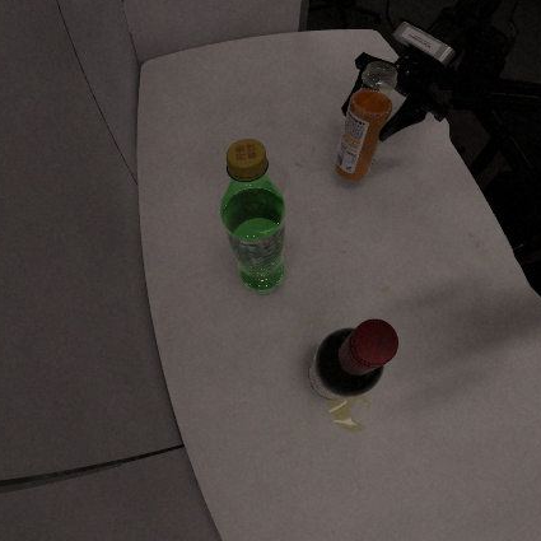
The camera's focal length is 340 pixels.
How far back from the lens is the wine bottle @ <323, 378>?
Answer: about 10.7 in
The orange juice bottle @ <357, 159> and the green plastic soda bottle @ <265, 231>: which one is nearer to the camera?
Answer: the green plastic soda bottle
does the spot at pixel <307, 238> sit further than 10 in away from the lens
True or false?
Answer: true
